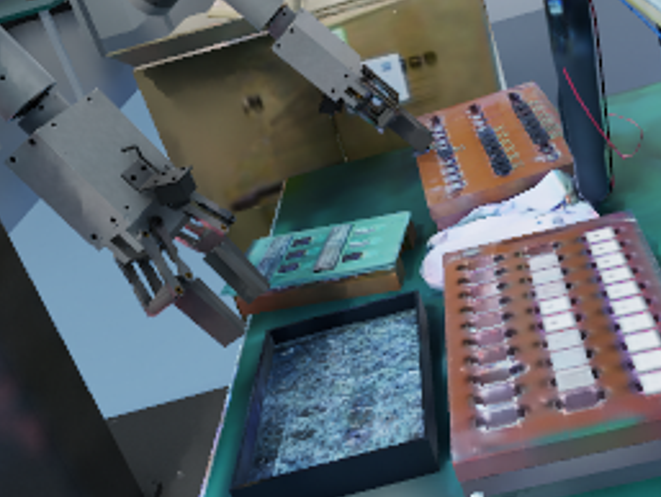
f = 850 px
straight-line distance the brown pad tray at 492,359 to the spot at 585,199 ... 10.9 inches
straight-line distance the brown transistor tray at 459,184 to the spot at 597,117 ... 8.1 inches
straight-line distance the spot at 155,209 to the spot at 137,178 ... 1.1 inches
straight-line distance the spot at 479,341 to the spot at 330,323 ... 7.6 inches
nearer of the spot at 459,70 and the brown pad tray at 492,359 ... the brown pad tray at 492,359
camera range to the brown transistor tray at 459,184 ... 38.7 inches
